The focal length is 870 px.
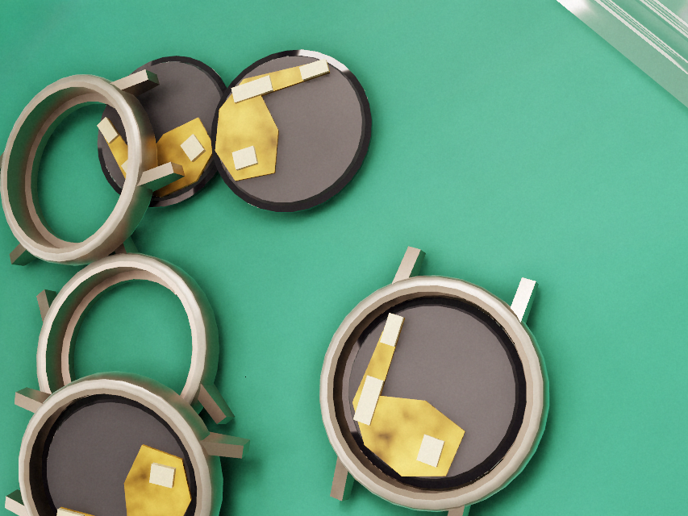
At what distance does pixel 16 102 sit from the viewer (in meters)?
0.223

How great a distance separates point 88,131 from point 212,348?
6.8cm

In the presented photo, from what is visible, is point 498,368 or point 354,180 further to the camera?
point 354,180

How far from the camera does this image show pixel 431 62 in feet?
0.605

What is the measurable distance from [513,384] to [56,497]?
3.92 inches

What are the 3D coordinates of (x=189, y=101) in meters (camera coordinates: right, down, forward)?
(-0.036, -0.036, 0.200)

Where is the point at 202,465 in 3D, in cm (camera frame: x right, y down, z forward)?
(-2.8, 4.1, 17.2)

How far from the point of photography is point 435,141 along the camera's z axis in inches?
7.13

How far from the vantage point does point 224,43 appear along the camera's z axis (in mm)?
204

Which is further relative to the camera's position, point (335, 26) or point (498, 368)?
point (335, 26)

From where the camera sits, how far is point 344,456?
168 millimetres

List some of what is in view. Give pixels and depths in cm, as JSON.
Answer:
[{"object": "dark grey disc", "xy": [271, 152], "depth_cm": 18.7}, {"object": "metal ring", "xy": [35, 233], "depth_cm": 20.8}]

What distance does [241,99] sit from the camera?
190mm

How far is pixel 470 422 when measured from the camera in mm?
163

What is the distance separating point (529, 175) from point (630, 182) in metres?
0.019

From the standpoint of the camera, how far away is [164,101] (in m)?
0.203

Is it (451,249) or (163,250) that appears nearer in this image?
(451,249)
